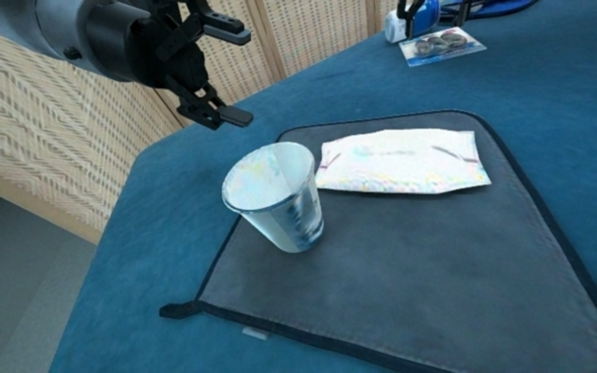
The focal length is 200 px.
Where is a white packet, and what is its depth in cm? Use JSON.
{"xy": [362, 164], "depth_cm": 23.2}
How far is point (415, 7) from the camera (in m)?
0.408
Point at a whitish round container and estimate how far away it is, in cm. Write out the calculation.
Pixel: (273, 176)
Edge pixels: (243, 158), (323, 222)
Span in pixels = sqrt((323 - 243)^2 + (222 - 158)^2) = 102 px
Real span: about 9.9 cm
Distance = focal length * real span / span in pixels = 200 * 9.9 / 102 = 19.4 cm
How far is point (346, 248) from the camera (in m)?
0.193
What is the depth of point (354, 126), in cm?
32.5
